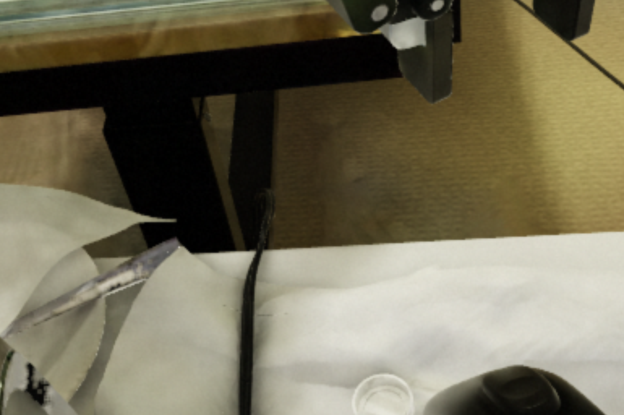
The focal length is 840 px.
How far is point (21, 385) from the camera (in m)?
0.301
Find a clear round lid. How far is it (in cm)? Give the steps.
Position in the image: (383, 396)
Endpoints: (351, 405), (412, 405)
Apparent size = 412 - 351 = 61 px
True size ≈ 3.0 cm
Depth = focal length * true size / apparent size = 840 * 3.0 / 61 = 41.3 cm
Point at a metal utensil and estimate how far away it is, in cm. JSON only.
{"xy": [120, 278], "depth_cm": 49.7}
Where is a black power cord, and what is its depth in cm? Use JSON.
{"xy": [248, 310], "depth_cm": 47.4}
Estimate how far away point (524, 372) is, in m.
0.234
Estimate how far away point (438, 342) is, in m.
0.428
